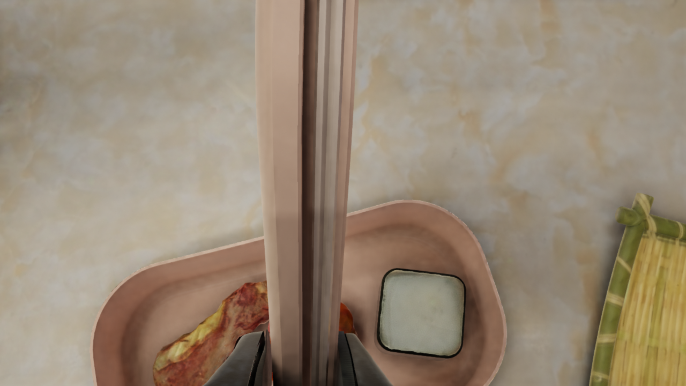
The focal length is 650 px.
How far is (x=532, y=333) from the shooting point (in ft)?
1.138

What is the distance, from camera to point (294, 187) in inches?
3.41

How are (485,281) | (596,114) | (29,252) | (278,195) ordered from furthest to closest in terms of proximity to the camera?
(596,114)
(29,252)
(485,281)
(278,195)

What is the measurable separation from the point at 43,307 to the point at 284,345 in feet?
0.917

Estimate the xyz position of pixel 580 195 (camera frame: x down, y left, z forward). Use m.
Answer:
(0.001, -0.135, 0.371)

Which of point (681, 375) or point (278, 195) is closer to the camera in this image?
point (278, 195)

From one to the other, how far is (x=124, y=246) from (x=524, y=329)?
222 mm

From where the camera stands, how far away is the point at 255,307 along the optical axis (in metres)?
0.326

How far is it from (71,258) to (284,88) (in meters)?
0.315

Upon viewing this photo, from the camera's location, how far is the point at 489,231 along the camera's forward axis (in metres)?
0.363

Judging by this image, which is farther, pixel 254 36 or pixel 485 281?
pixel 254 36

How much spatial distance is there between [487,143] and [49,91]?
260mm

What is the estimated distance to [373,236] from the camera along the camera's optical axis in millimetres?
357

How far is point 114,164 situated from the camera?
0.372 metres

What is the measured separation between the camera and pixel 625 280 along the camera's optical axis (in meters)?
0.332

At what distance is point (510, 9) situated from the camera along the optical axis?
40.7 centimetres

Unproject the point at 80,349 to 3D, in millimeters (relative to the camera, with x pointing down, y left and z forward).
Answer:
(82, 138, 341)
